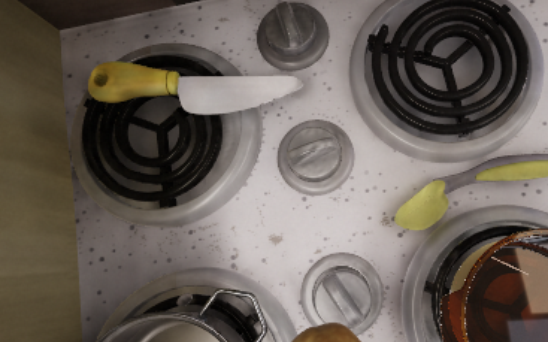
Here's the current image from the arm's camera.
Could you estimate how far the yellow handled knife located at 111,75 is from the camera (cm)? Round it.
about 25cm
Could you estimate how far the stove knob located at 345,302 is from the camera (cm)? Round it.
about 18cm
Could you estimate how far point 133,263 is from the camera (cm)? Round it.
about 25cm
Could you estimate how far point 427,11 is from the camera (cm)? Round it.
about 22cm
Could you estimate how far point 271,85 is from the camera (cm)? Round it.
about 23cm
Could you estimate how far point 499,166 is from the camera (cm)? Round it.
about 18cm
